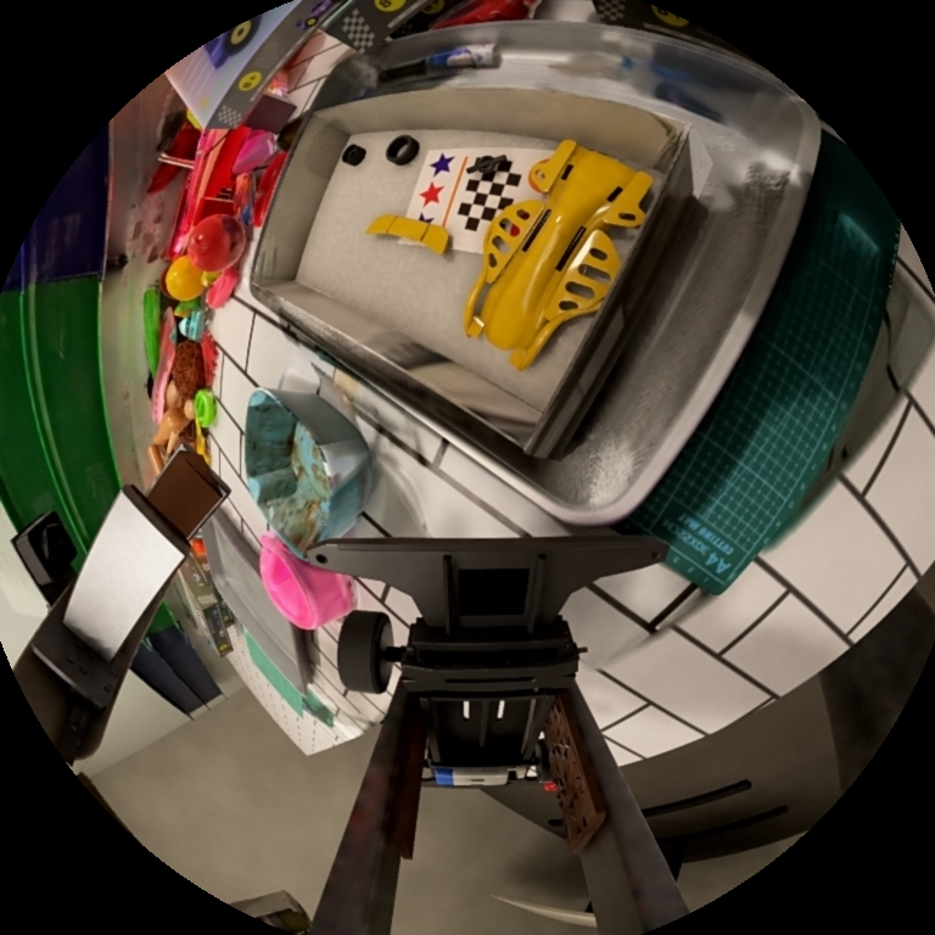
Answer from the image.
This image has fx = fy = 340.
| the red ball at [217, 248] from gripper fingertips | 40.8 centimeters |
| closer to gripper tips (the stained light blue tub at [284, 432], the yellow body shell at [583, 183]) | the yellow body shell |
